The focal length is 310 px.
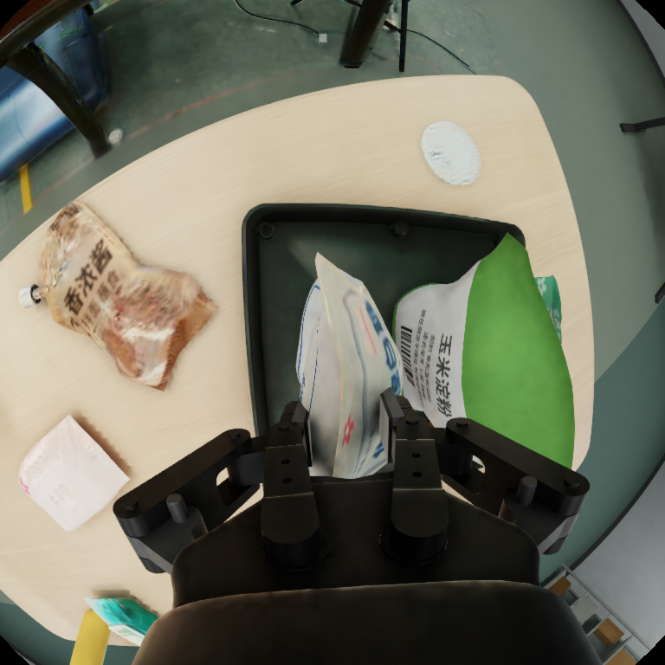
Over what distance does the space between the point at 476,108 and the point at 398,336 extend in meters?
0.29

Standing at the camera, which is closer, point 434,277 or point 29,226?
point 434,277

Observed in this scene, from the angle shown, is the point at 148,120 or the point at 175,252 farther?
the point at 148,120

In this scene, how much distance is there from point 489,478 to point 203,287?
0.25 meters

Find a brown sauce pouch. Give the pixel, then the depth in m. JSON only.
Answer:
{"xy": [106, 275], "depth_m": 0.216}

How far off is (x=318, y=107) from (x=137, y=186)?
18.3cm

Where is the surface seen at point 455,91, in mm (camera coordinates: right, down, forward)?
(142, -278, 262)

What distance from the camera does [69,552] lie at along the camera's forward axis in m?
0.26

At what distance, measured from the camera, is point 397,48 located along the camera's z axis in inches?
34.18

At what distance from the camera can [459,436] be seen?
9.7 cm

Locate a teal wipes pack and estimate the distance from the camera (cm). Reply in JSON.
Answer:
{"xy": [138, 624], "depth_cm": 26.1}

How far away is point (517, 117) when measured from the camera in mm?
283

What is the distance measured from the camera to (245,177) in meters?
0.24

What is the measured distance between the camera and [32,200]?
69.4 centimetres

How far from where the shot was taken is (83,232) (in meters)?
0.21

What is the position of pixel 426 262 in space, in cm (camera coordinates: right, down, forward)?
(9.1, -6.8, 28.6)

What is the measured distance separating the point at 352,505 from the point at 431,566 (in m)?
0.03

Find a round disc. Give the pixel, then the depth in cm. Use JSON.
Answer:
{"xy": [444, 147], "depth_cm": 27.0}

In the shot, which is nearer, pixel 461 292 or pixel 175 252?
pixel 461 292

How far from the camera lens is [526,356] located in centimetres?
14.3
